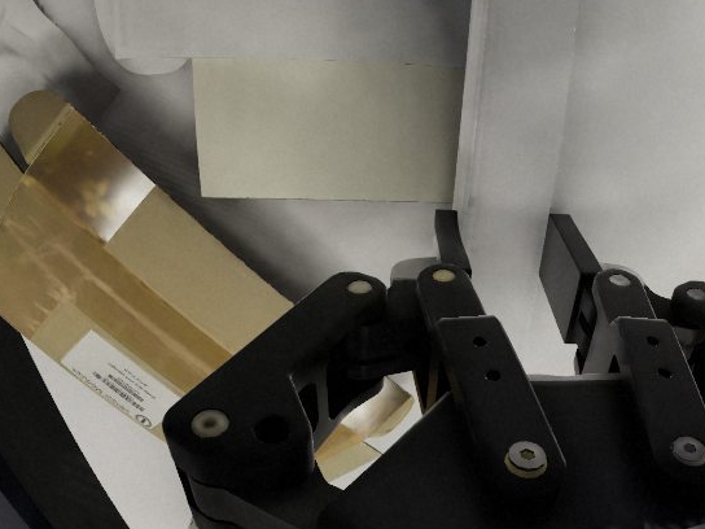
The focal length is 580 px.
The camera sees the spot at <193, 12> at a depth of 249 mm.
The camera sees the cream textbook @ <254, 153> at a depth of 285 mm.
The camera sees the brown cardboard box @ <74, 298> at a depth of 308 mm.
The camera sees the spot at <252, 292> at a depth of 305 mm.
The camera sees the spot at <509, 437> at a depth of 79 mm.
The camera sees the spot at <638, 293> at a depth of 119 mm.
